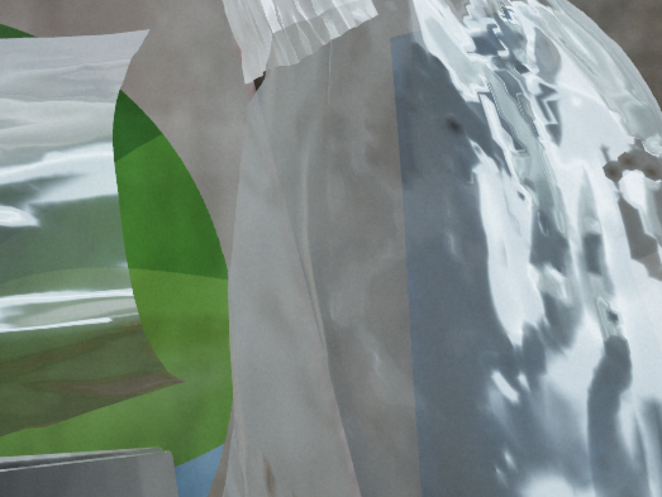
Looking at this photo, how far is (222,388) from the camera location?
15.9 cm

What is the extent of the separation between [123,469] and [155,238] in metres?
0.076

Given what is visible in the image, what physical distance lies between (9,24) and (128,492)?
109 millimetres

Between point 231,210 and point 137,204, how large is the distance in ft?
0.055

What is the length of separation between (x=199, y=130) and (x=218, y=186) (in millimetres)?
11

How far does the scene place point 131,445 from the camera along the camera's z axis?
15.8cm

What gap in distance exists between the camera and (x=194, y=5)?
0.169 metres

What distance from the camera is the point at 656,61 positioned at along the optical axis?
16.7 centimetres

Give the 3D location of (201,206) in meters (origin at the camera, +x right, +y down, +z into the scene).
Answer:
(-0.023, -0.007, 0.164)

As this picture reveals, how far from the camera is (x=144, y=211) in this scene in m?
0.164

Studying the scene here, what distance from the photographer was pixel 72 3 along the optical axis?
0.171m

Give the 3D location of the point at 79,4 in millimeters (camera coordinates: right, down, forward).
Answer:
(-47, -45, 171)

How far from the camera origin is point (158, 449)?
11.2cm

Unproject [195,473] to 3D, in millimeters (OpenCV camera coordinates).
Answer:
(-23, 38, 157)

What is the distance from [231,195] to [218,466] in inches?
1.85

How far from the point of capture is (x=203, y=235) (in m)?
0.163

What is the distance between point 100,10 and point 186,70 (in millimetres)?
20

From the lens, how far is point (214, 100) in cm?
16.6
